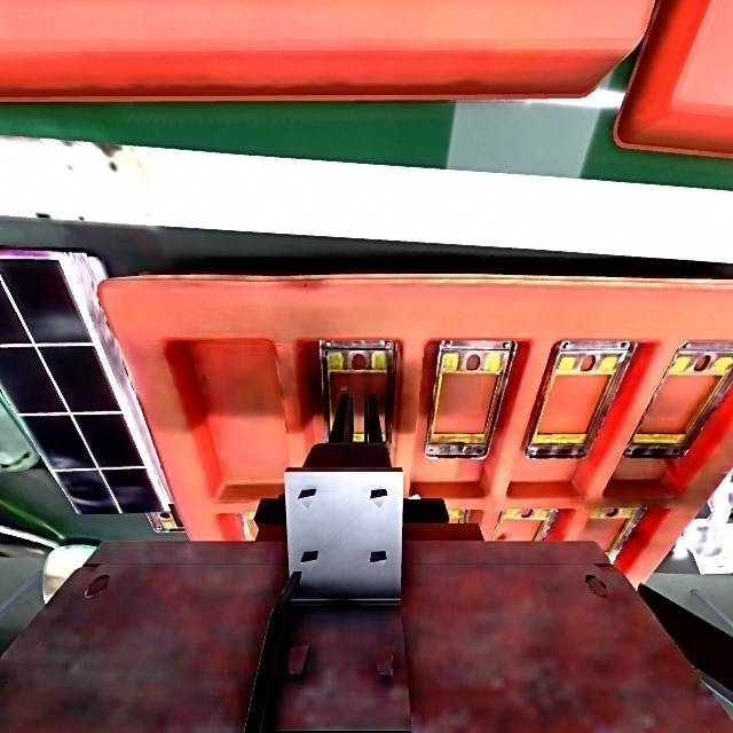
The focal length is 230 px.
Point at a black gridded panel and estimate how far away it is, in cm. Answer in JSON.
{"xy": [42, 388], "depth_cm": 18.5}
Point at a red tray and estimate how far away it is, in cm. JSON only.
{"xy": [239, 392], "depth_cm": 16.0}
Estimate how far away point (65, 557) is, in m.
0.265
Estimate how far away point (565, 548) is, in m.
0.068
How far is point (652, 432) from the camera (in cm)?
17.6
